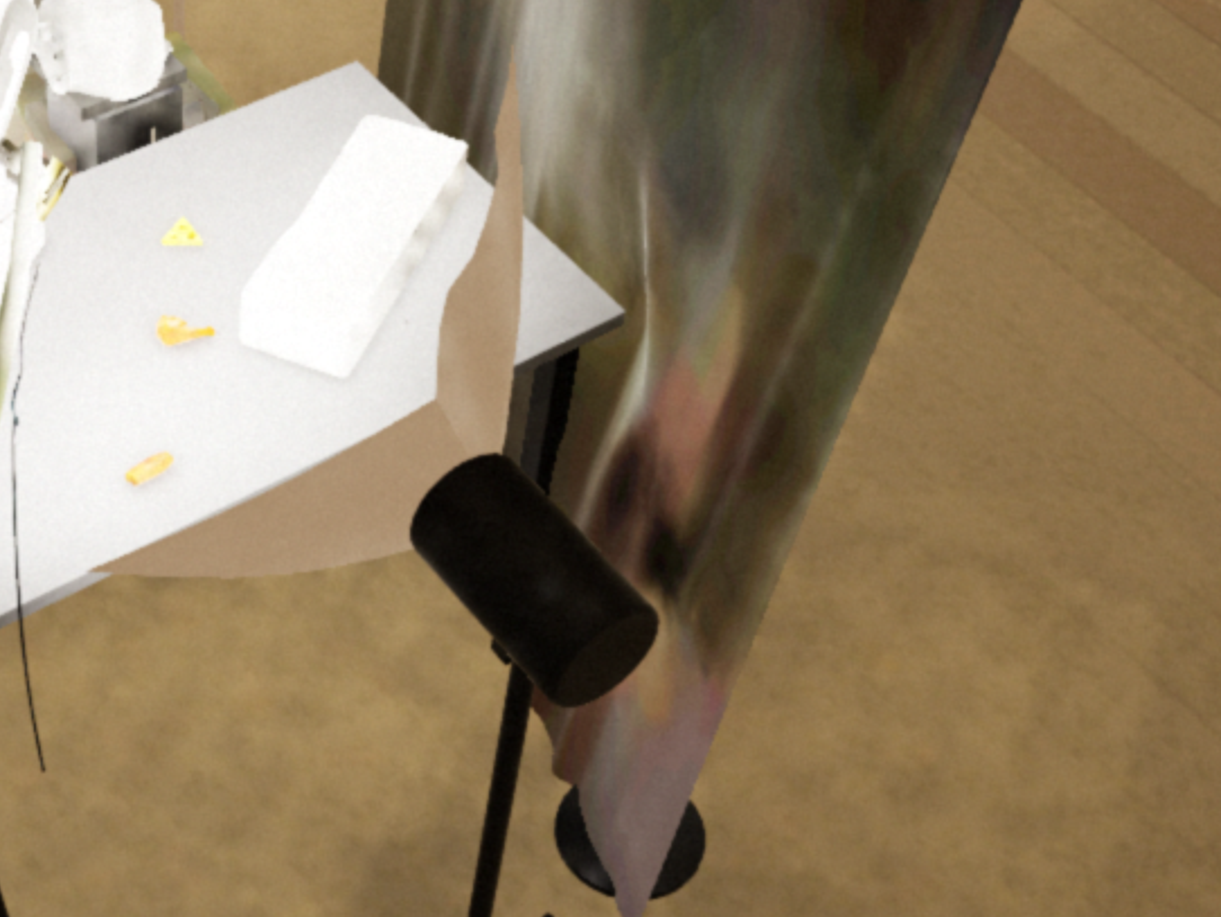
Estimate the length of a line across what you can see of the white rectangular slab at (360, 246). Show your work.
True span ≈ 15.7 cm
Opposite edges: (304, 211), (408, 276)
Span in pixels = √((408 − 304)² + (276 − 211)²) = 123 px
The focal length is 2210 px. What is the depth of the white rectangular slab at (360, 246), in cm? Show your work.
Depth = focal length × true span ÷ span in pixels = 2210 × 15.7 ÷ 123 = 282.1 cm
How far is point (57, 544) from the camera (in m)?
2.55
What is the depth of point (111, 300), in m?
2.81
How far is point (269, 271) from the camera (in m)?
2.74
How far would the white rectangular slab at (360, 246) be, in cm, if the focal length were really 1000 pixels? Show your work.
Depth = focal length × true span ÷ span in pixels = 1000 × 15.7 ÷ 123 = 127.6 cm
